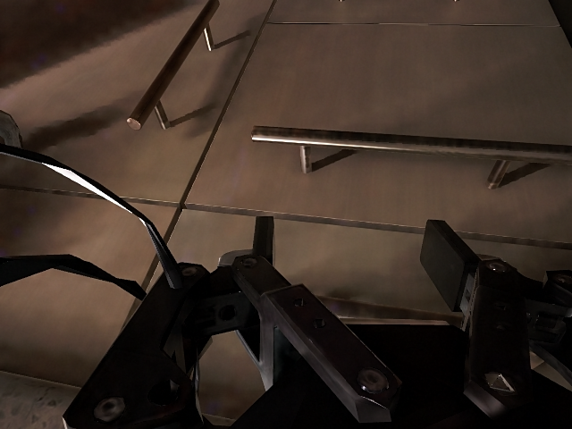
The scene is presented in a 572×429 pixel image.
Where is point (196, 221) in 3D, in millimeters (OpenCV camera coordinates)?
(-64, 5, 269)

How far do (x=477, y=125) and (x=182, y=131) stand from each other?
0.809 feet

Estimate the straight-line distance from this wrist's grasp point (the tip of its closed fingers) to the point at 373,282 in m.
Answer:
0.07

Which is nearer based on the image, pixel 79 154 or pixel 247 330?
pixel 247 330

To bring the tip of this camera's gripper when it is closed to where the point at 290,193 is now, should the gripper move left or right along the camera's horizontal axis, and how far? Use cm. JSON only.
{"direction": "left", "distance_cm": 2.4}

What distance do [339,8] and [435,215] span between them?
0.32 metres

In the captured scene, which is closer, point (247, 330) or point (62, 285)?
point (247, 330)

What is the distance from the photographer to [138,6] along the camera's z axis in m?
0.50

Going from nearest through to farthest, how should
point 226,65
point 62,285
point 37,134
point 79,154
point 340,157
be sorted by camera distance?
point 62,285 → point 340,157 → point 79,154 → point 37,134 → point 226,65

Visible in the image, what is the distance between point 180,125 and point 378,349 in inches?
11.58

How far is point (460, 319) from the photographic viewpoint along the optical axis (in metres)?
0.17

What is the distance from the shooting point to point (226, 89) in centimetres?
36.5

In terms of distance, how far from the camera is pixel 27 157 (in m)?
0.08

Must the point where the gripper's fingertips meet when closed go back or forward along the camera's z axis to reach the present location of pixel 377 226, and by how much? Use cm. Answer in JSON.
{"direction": "forward", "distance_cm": 8.4}

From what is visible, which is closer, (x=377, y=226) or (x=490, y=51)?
(x=377, y=226)

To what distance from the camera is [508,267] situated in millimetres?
122

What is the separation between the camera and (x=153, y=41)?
1.431 feet

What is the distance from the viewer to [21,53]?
17.56 inches

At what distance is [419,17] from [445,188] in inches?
10.00

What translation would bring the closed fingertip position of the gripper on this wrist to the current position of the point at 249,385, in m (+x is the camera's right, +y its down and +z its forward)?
(-0.046, 0.082, 0.025)

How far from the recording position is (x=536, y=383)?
8.4cm

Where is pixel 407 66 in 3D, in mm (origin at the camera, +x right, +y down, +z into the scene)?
(116, -142, 362)

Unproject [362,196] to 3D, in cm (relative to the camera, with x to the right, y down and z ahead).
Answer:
(5.5, -1.3, 26.9)

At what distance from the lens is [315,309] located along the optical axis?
9.2 cm

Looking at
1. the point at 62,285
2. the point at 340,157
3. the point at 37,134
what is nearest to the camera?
the point at 62,285

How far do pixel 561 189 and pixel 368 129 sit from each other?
142 mm

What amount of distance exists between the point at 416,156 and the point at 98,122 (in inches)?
11.15
